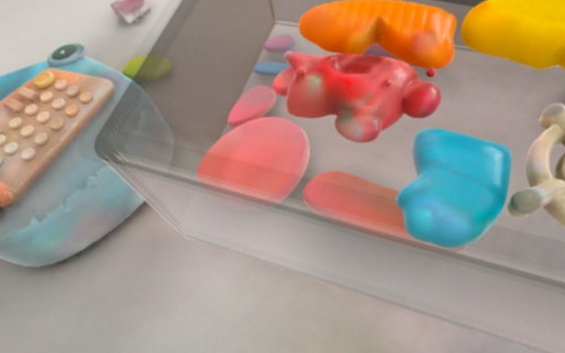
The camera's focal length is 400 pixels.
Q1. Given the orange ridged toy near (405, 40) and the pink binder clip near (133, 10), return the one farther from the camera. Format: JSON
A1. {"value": "pink binder clip"}

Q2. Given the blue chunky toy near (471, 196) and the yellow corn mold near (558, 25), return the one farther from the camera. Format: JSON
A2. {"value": "yellow corn mold"}

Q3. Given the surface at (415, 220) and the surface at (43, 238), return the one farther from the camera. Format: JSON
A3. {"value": "surface at (43, 238)"}

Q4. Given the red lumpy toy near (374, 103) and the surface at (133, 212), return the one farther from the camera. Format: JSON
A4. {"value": "surface at (133, 212)"}

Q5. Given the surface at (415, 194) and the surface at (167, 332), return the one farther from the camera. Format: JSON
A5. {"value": "surface at (167, 332)"}

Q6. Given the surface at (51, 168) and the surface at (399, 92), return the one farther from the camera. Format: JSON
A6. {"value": "surface at (51, 168)"}

